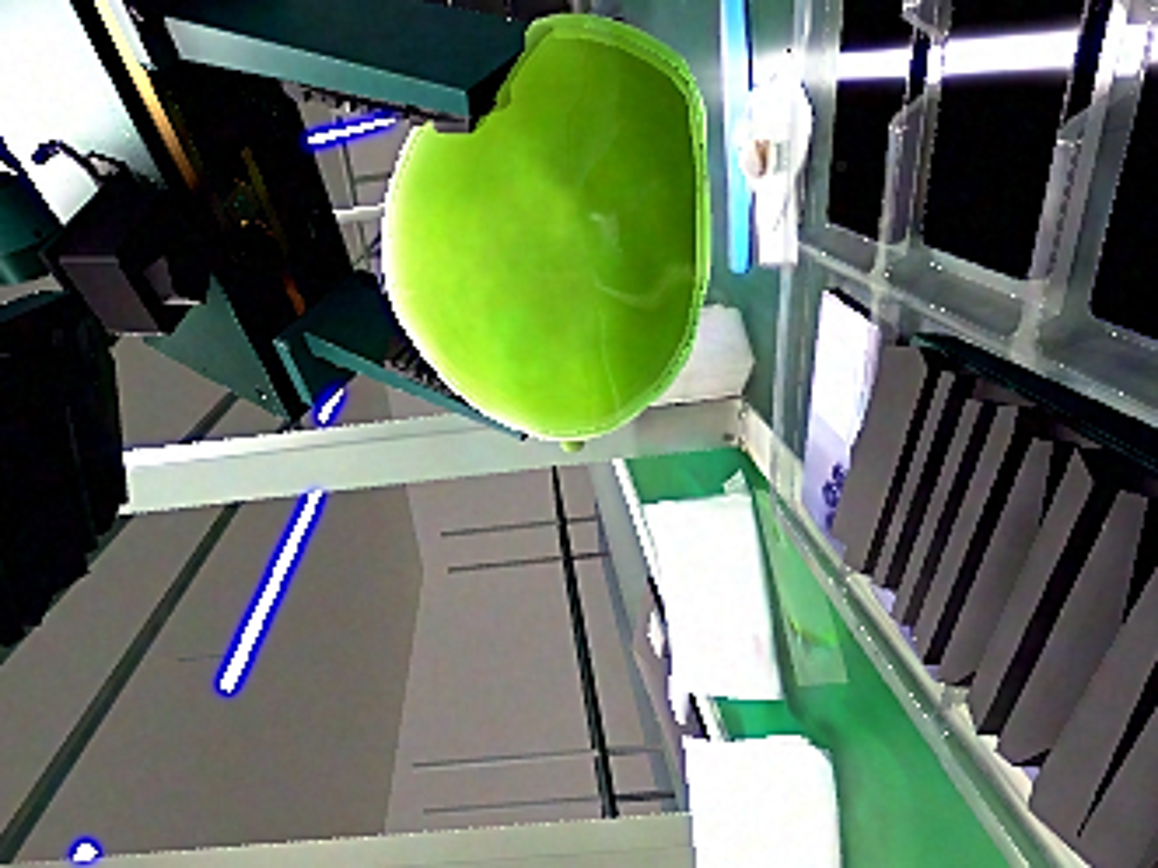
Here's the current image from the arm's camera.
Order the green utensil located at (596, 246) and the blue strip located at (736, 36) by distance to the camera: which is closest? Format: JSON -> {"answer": "green utensil"}
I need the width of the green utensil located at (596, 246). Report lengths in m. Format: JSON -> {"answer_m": 0.056}
